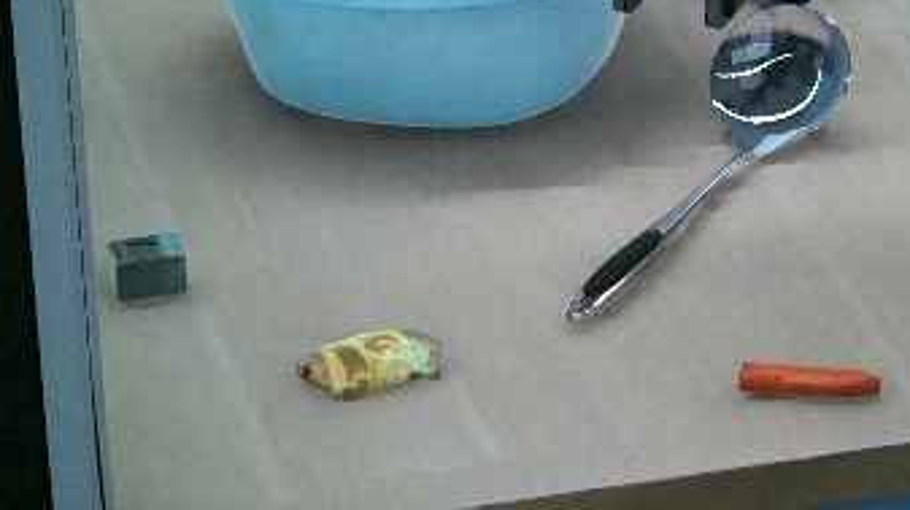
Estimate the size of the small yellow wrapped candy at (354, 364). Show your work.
Actual size ≈ 6.5 cm
Edge pixels: (300, 375), (445, 346)
Size in the image = √((445 − 300)² + (375 − 346)²) = 148 px
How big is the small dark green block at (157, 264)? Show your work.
Actual size ≈ 3.6 cm
Edge pixels: (108, 272), (186, 261)
Size in the image = √((186 − 108)² + (272 − 261)²) = 79 px
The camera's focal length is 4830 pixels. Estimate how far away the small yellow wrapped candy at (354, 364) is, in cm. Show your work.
Depth = focal length × actual size ÷ size in the image = 4830 × 6.5 ÷ 148 = 212.1 cm
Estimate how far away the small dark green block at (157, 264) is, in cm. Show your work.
Depth = focal length × actual size ÷ size in the image = 4830 × 3.6 ÷ 79 = 220.1 cm
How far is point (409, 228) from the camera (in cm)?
225.8
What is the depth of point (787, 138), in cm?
232.7
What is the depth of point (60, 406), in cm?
177.6
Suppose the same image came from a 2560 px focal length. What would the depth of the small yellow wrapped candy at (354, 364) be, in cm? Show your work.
Depth = focal length × actual size ÷ size in the image = 2560 × 6.5 ÷ 148 = 112.4 cm
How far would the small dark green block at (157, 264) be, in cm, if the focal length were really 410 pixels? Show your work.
Depth = focal length × actual size ÷ size in the image = 410 × 3.6 ÷ 79 = 18.7 cm
